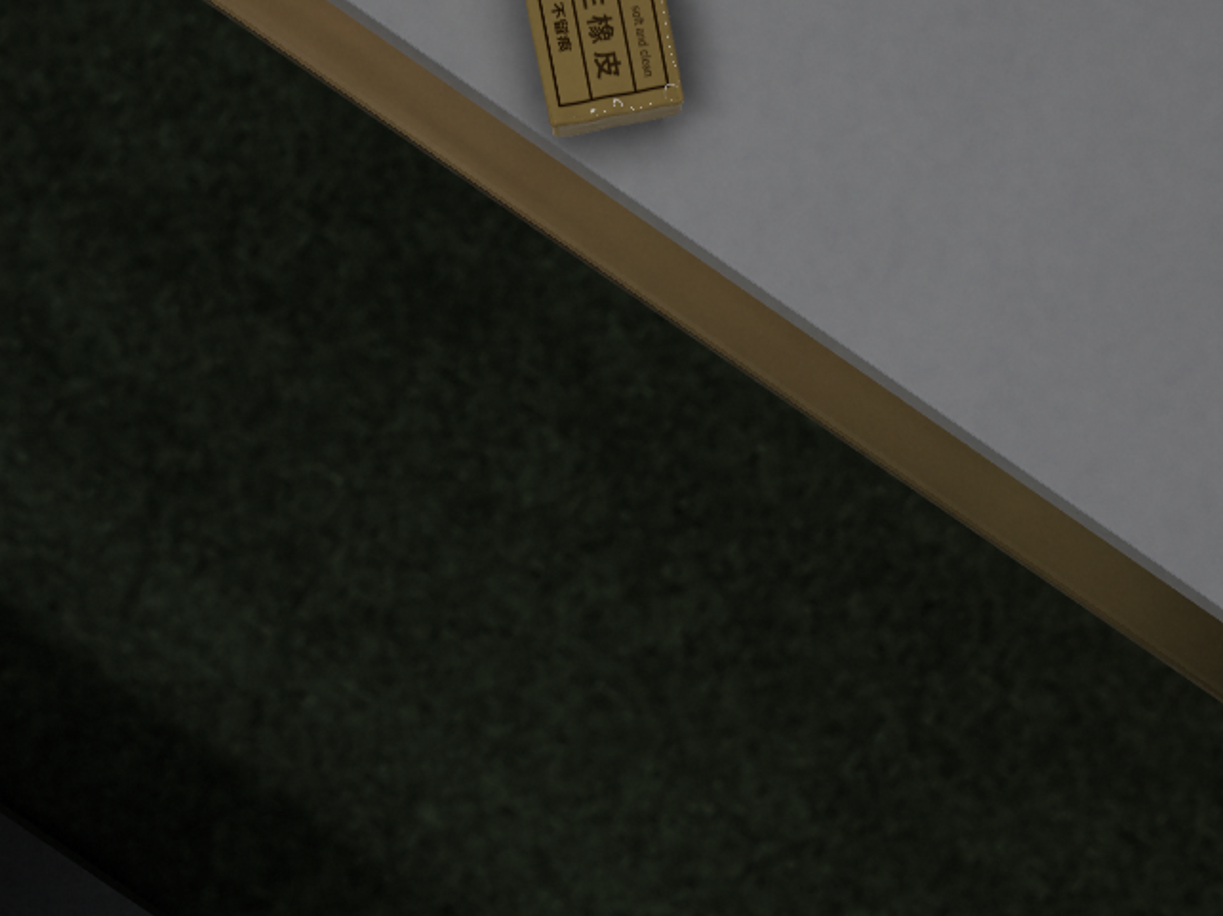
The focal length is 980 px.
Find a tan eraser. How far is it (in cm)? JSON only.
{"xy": [580, 21], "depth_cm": 15.6}
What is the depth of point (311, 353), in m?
0.83
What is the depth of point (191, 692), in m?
0.83
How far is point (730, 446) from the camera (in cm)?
83.6
